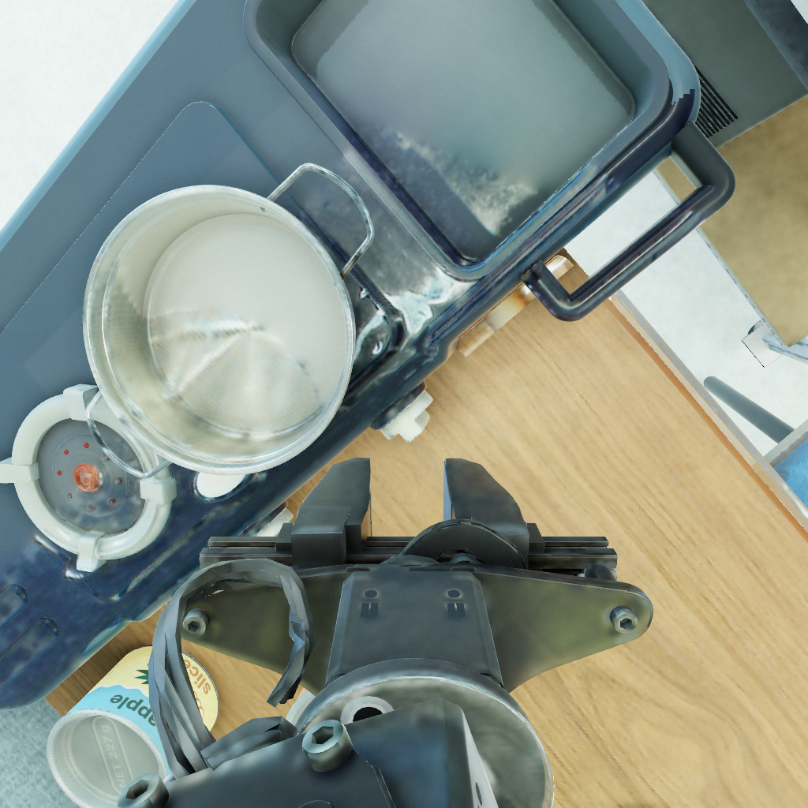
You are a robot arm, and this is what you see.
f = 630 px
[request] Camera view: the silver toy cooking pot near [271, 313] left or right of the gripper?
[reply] left
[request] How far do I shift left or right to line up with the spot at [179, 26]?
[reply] left 8.7 cm
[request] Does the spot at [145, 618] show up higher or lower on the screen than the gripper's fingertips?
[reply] lower
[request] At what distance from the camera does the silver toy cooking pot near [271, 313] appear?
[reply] 24.3 cm
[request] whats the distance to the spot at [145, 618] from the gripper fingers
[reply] 19.4 cm
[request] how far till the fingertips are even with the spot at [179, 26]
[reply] 8.4 cm
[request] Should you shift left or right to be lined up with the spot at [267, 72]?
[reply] left
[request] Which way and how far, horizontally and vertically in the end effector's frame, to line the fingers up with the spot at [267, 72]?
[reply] left 5.3 cm and up 13.8 cm
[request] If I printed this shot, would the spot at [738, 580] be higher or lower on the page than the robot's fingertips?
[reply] lower
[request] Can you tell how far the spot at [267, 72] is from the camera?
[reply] 23.7 cm
